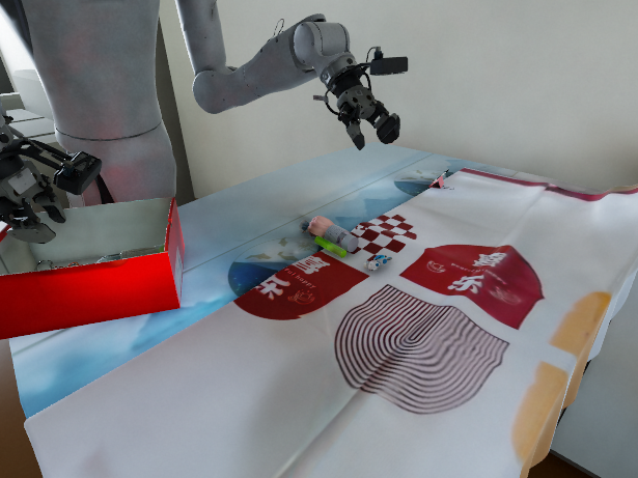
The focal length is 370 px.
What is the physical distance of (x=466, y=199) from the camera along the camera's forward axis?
95.7 cm

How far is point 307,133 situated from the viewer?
1694mm

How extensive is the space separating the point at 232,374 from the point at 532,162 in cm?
109.1

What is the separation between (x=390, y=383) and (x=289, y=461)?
14.6 centimetres

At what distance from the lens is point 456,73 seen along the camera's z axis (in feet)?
3.874

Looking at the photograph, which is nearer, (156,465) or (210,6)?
(156,465)

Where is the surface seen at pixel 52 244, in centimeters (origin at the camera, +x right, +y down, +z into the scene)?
(-49.8, 1.0, 68.6)

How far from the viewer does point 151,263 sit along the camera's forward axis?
0.543m

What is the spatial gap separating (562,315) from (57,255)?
88.7 centimetres

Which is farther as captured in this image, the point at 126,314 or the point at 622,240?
the point at 622,240

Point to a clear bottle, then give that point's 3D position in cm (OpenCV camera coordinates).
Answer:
(336,234), at (3.5, -0.8, 72.9)

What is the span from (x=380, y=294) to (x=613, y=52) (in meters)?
0.894

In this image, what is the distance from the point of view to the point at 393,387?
1.449 feet

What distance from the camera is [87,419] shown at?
423 mm

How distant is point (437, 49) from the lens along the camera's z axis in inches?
46.93

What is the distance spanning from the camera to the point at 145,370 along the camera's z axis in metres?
0.483

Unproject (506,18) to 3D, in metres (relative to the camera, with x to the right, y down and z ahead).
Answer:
(0.524, -0.617, 1.042)

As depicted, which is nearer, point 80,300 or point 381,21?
point 80,300
